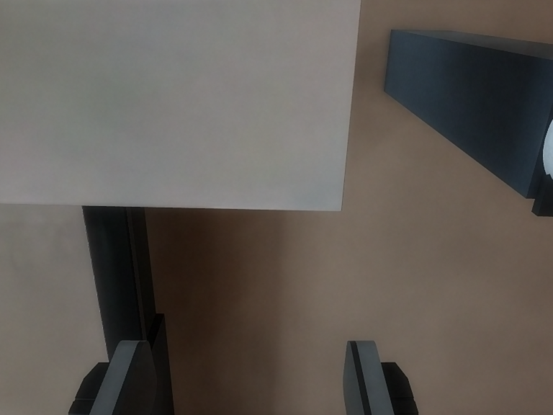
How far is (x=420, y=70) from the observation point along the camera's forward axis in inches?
31.91

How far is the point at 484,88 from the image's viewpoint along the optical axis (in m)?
0.568

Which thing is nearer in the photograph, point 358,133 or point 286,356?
point 358,133

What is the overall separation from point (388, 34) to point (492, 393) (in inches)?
48.47

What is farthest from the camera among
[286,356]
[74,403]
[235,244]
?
[286,356]

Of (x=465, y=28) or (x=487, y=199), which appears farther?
(x=487, y=199)

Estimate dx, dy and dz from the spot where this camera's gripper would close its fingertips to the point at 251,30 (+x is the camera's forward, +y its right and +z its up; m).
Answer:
(0.209, -0.011, 0.177)

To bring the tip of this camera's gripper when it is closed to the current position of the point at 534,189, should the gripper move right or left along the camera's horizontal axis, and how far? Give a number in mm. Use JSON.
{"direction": "right", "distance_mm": 282}

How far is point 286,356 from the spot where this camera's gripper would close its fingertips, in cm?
137.3

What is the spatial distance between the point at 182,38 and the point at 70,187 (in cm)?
16.1

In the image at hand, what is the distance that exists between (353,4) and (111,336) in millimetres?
1013

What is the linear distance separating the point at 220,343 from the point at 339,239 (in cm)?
51.4

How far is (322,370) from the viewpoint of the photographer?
144.9 cm

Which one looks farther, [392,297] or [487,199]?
[392,297]

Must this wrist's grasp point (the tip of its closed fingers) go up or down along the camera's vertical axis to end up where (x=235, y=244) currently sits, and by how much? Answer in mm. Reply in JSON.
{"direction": "down", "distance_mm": 60}

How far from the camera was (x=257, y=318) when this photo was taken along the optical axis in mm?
1359

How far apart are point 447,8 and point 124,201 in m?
0.922

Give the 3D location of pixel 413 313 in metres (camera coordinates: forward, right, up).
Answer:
(1.357, 0.422, -0.327)

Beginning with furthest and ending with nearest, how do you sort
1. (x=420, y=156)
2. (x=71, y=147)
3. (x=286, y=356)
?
(x=286, y=356) → (x=420, y=156) → (x=71, y=147)

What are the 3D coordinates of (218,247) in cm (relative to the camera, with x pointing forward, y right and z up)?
(125.3, -16.5, -11.4)

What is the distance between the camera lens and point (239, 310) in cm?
134.6

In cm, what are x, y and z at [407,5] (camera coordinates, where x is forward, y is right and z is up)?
(99.8, 29.6, 45.7)

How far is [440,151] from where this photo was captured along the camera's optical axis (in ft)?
3.746

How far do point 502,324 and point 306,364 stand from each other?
0.630 meters

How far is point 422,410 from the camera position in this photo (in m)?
1.529

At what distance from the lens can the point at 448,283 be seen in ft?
4.304

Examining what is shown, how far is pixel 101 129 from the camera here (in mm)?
359
